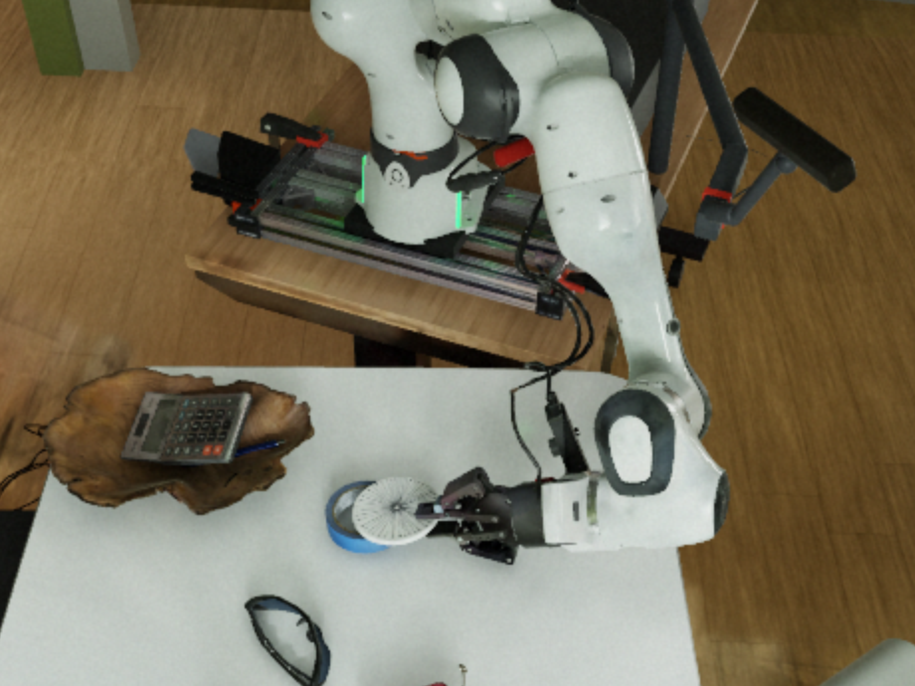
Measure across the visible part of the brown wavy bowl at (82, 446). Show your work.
True span ≈ 29.7 cm
Opposite edges: (44, 432), (292, 450)
Span in the image = √((292 − 44)² + (450 − 432)²) = 249 px
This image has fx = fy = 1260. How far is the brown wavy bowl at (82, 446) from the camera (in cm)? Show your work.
Depth = focal length × true span ÷ span in the image = 1260 × 29.7 ÷ 249 = 150.3 cm
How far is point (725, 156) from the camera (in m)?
1.57
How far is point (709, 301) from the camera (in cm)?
300.6
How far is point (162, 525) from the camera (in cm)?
148.6
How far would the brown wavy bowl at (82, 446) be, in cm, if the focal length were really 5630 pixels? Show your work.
Depth = focal length × true span ÷ span in the image = 5630 × 29.7 ÷ 249 = 671.5 cm
